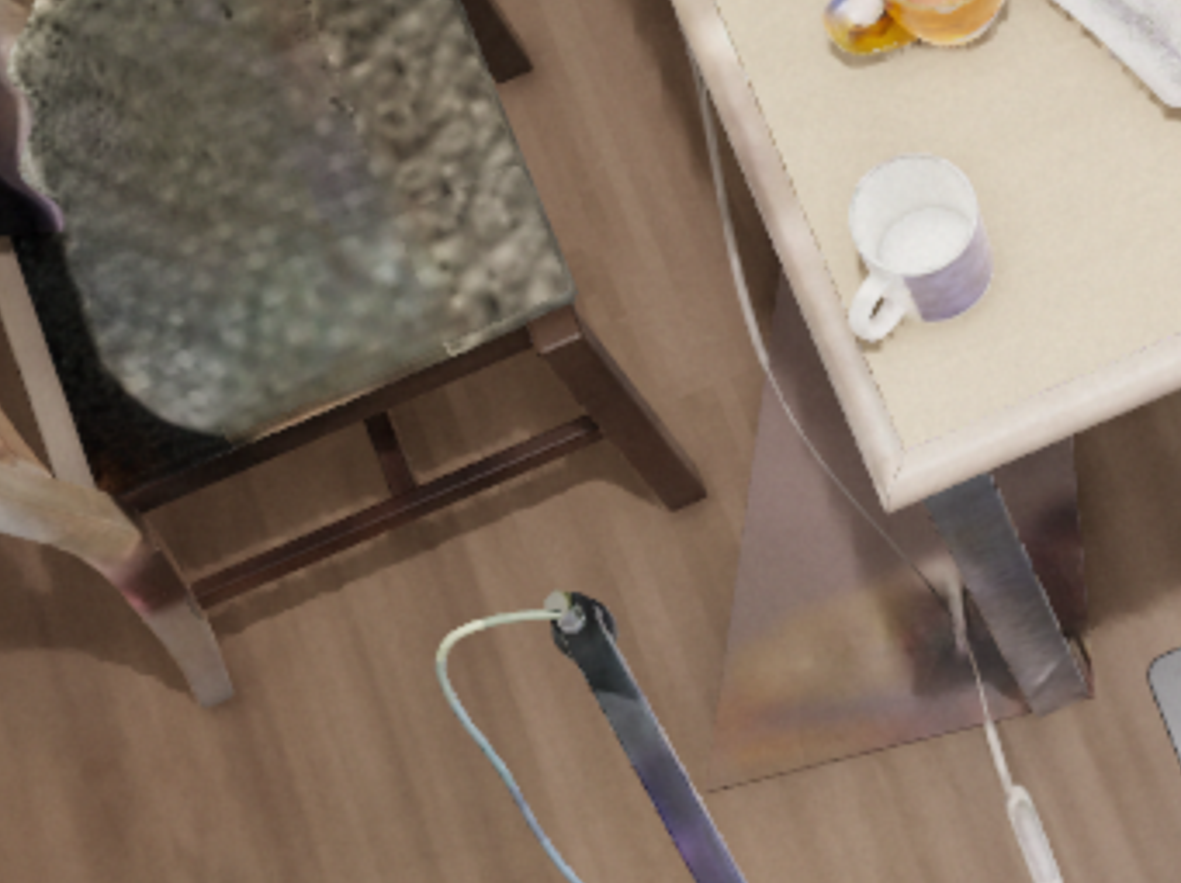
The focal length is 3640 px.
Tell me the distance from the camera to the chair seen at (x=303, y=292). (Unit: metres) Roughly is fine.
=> 2.6
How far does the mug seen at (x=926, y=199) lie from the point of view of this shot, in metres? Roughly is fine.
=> 2.2
